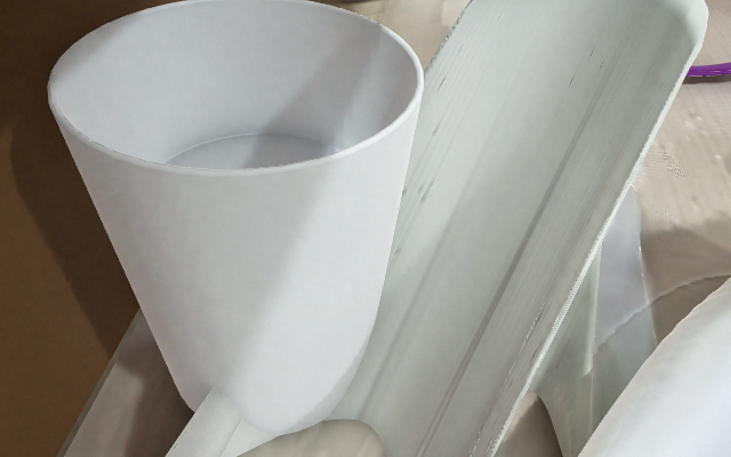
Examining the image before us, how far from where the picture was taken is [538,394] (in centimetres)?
23.0

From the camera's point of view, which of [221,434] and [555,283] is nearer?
[555,283]

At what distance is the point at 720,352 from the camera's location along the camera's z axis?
0.169 metres

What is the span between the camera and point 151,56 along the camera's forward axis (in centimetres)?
18.2

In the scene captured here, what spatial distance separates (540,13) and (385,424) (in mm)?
153

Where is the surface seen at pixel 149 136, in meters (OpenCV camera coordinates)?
(-0.073, -0.031, 0.192)

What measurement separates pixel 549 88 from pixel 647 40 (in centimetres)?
3.0

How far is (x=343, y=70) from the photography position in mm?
194

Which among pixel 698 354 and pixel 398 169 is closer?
pixel 398 169

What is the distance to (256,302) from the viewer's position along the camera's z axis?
0.494ft

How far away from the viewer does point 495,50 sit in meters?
0.189

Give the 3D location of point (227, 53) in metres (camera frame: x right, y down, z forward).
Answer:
(-0.047, -0.060, 0.197)

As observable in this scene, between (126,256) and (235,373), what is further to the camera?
(235,373)

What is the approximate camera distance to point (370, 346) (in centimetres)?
21.1

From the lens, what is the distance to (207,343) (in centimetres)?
16.7

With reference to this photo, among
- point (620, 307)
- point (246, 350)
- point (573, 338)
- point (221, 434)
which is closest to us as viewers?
point (246, 350)

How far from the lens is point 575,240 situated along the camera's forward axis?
159 mm

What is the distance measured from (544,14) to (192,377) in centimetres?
16.4

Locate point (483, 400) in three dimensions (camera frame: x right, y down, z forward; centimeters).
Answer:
(3.4, 4.9, 16.3)

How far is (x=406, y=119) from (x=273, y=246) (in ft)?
0.145

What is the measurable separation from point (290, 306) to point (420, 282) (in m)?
0.063

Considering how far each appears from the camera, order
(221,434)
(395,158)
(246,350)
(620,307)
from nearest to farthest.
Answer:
(395,158) → (246,350) → (221,434) → (620,307)

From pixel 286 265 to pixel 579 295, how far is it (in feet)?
0.442
